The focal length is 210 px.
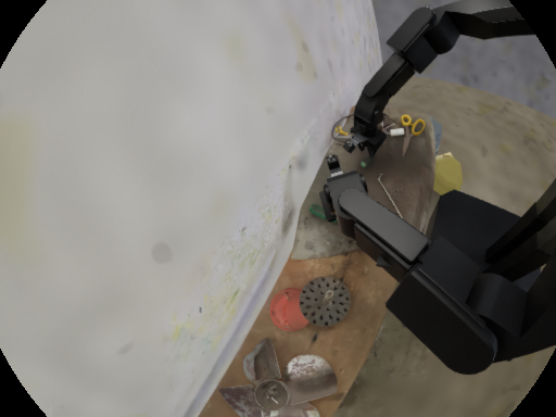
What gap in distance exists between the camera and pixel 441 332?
0.531 ft

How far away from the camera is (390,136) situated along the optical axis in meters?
0.729

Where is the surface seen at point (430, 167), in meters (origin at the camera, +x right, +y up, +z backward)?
(0.575, 0.153, -0.656)

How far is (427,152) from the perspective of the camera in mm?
656

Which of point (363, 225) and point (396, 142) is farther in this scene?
point (396, 142)

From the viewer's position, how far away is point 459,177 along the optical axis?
77.5 cm

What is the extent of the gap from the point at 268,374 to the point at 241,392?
0.309 ft

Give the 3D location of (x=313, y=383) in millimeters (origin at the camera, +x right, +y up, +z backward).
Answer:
(86, -426, -394)

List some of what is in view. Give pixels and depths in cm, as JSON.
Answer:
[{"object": "grey perforated disc", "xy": [318, 306], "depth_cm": 50.7}, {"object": "yellow handled shears", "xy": [405, 142], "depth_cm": 67.8}, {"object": "fan blade assembly", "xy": [260, 369], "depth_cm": 46.3}]

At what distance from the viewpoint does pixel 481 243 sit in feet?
1.848

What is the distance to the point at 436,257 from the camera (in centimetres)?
20.0

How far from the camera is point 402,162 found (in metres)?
0.652

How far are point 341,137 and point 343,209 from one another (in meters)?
0.593

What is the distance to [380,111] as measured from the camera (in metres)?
0.490

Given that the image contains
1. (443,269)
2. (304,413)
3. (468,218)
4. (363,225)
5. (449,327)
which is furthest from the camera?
(468,218)

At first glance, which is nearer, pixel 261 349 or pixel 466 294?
pixel 466 294

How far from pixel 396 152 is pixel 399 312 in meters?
0.636

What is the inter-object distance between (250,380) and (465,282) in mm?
566
